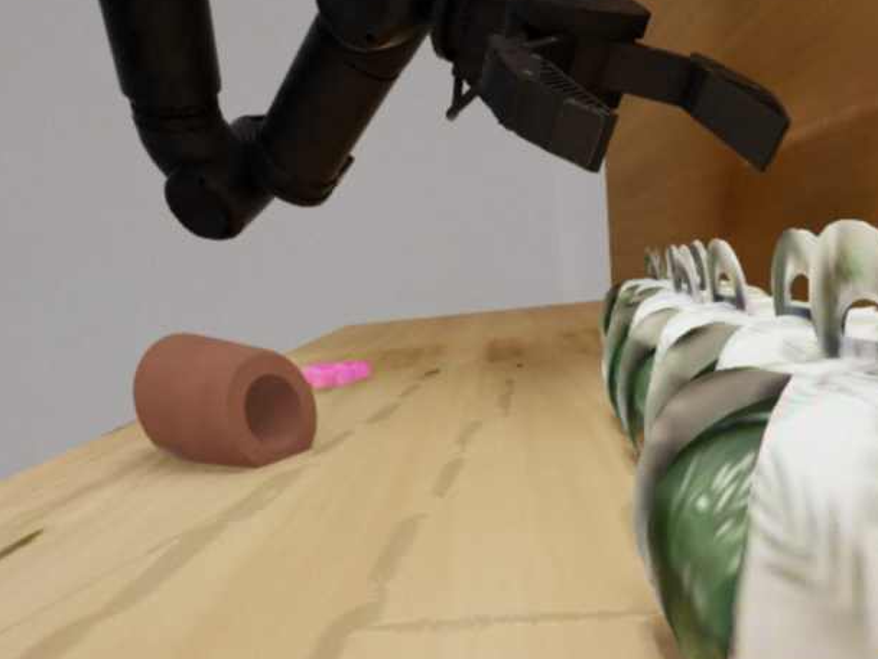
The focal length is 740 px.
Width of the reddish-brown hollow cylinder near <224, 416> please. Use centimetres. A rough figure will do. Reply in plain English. My estimate is 6 centimeters.
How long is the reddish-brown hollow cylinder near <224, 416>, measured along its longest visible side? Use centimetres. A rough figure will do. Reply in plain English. Roughly 9 centimeters at its longest.
